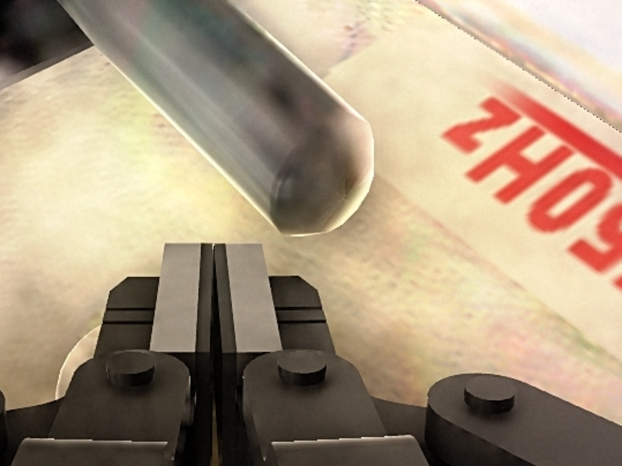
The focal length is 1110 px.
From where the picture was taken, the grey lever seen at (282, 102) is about 15.8 cm away.
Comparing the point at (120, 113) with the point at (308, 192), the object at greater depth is the point at (120, 113).
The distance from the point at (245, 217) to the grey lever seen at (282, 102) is 3.6 cm.
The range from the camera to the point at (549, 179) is 19.9 cm.
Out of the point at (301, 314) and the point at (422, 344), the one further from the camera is the point at (422, 344).
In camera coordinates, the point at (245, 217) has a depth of 19.0 cm.
